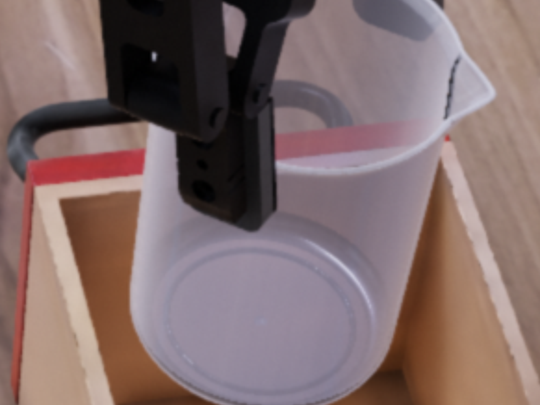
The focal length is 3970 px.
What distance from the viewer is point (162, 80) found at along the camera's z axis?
0.871 metres

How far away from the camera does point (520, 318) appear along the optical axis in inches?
44.35

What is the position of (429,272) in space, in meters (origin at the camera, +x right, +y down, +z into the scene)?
(0.043, 0.019, 1.067)

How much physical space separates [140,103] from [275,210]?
6.1 cm

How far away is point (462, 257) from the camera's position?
1.034 metres

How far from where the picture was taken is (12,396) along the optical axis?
108.9 centimetres

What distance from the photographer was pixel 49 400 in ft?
3.402

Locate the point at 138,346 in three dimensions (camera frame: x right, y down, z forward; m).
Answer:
(-0.036, 0.039, 1.072)

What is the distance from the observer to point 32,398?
106.2 cm

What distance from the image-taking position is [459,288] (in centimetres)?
104.0

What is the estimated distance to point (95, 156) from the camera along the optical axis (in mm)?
1032

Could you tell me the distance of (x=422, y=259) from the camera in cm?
107.3

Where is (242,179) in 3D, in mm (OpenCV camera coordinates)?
(-6, -5, 906)
